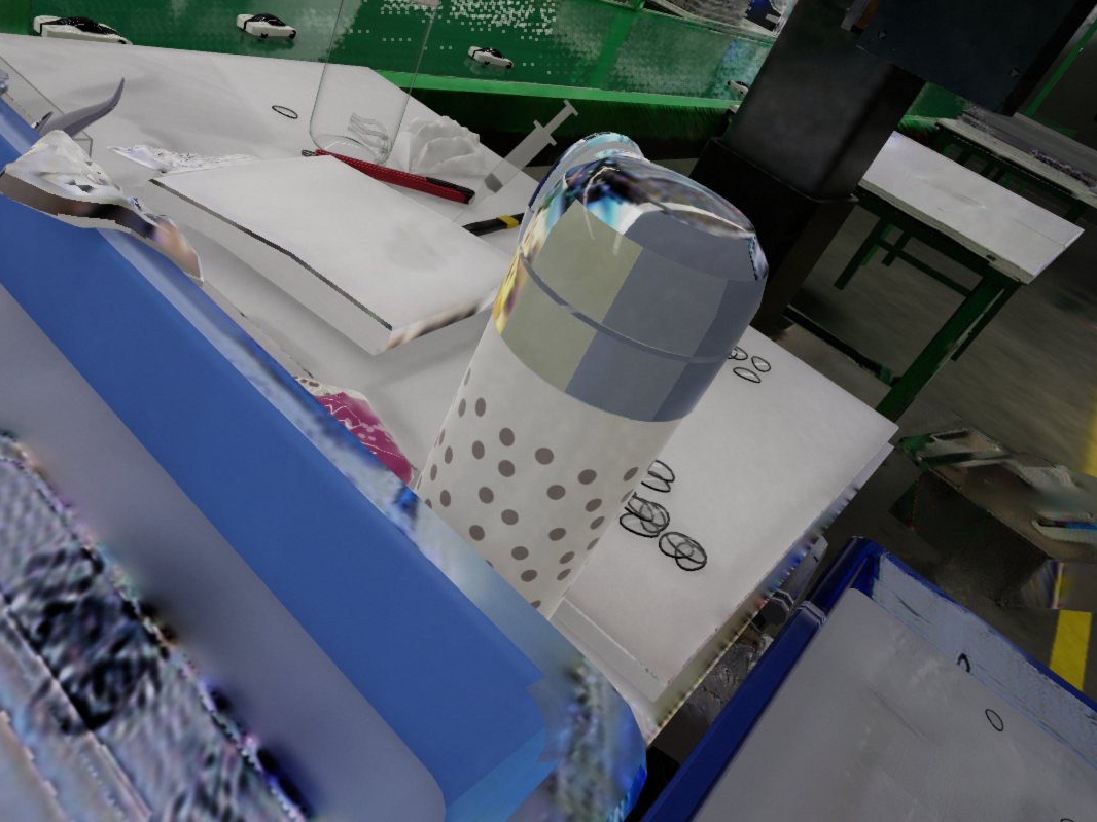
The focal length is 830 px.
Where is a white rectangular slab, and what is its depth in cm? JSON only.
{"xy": [295, 225], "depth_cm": 42.5}
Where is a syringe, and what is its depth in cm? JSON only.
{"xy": [520, 151], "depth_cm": 47.9}
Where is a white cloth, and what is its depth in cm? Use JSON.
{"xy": [456, 150], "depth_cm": 67.2}
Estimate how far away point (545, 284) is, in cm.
21.4
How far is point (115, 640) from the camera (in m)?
0.22
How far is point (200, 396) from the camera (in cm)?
25.9
